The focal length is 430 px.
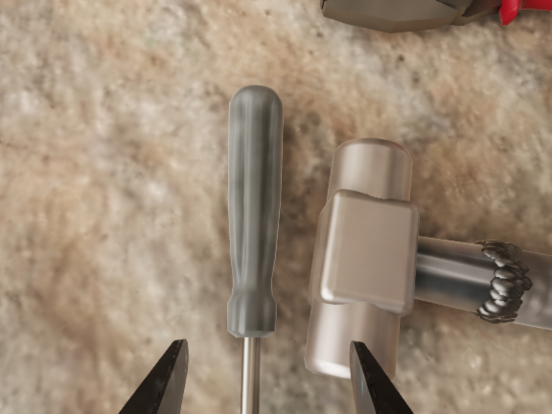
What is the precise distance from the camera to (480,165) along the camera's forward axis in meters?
0.181

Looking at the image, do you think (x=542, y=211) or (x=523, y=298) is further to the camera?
(x=542, y=211)

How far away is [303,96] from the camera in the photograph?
0.185 meters

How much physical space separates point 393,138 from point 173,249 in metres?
0.101

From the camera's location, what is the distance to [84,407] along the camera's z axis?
144 millimetres

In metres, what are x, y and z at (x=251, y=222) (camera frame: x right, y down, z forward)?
(-0.008, 0.005, 0.146)

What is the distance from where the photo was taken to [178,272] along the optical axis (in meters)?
0.160

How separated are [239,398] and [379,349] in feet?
0.175

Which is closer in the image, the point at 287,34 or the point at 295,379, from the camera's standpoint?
the point at 295,379

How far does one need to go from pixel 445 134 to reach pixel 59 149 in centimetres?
15.8

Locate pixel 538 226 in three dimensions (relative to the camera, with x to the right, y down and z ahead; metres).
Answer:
(0.106, 0.008, 0.175)

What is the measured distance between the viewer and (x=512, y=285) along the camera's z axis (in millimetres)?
137

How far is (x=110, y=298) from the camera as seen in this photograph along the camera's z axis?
15.5 cm

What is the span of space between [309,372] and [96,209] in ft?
0.325

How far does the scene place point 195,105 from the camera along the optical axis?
18.0 cm

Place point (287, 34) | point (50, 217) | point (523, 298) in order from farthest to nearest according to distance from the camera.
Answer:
point (287, 34), point (50, 217), point (523, 298)

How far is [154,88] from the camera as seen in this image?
0.593 ft
